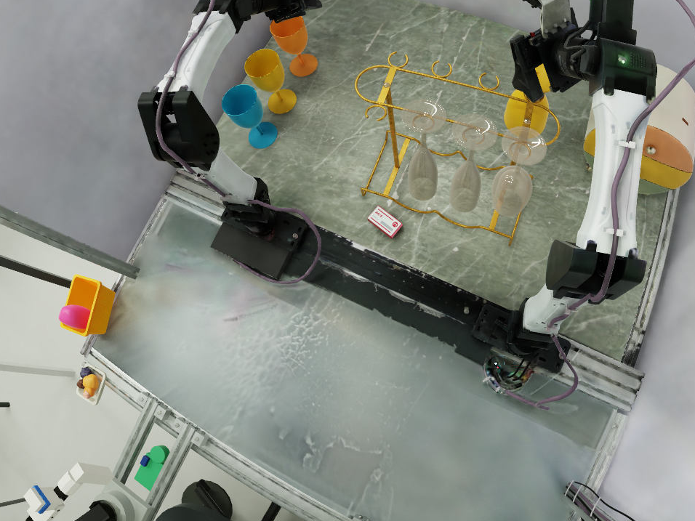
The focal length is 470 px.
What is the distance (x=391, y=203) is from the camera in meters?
1.03

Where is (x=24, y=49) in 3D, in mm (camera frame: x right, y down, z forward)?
(-532, -352, 597)

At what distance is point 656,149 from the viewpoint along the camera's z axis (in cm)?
74.6

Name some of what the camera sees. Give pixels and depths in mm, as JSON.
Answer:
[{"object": "orange plastic wine glass", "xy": [291, 30], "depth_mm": 1067}, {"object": "blue plastic wine glass", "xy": [246, 104], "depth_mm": 1038}, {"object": "clear wine glass", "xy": [429, 119], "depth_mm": 684}, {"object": "yellow plastic wine glass", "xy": [269, 63], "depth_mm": 1038}, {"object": "gold wine glass rack", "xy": [390, 75], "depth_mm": 728}]

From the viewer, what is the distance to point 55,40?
0.65m

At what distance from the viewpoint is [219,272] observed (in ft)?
3.45

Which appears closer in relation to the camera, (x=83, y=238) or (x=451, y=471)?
(x=451, y=471)

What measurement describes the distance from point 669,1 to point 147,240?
1.36m

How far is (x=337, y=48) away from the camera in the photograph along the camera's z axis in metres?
1.16

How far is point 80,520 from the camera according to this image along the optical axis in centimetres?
78.2

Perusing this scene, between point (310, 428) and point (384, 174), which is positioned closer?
point (310, 428)

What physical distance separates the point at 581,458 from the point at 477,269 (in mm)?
459

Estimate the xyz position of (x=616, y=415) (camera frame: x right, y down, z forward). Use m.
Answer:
(0.562, 0.321, 0.837)

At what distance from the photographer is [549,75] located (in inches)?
23.24

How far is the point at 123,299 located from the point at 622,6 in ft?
3.83

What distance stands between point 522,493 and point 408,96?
925 millimetres

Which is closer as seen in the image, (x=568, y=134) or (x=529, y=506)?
(x=529, y=506)

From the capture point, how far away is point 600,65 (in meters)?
0.44
